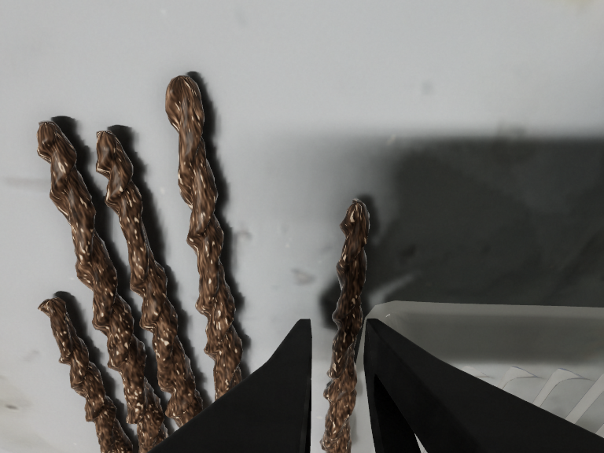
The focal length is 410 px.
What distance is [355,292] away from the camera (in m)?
0.10

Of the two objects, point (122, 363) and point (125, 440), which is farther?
point (125, 440)

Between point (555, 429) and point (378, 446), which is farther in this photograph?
point (378, 446)

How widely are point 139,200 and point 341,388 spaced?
8.1 centimetres

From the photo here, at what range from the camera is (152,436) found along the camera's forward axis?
0.457ft

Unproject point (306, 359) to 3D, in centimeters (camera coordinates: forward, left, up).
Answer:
(7.3, -0.1, -2.3)

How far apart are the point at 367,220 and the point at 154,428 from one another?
10.5 centimetres

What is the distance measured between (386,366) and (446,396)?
0.03 metres

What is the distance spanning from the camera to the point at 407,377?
0.223ft

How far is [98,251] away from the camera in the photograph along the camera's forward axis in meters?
0.10

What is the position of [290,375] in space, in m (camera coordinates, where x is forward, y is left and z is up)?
(0.065, 0.002, -0.023)

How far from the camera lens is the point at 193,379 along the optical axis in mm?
130

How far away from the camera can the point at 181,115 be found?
7.8cm

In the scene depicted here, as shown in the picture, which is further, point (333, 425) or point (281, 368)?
point (333, 425)

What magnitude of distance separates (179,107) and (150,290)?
0.05 meters

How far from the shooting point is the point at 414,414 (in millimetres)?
65

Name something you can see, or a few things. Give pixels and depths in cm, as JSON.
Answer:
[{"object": "brown twisted stick", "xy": [63, 167], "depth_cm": 8.4}]

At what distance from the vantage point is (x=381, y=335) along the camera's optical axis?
3.46 inches
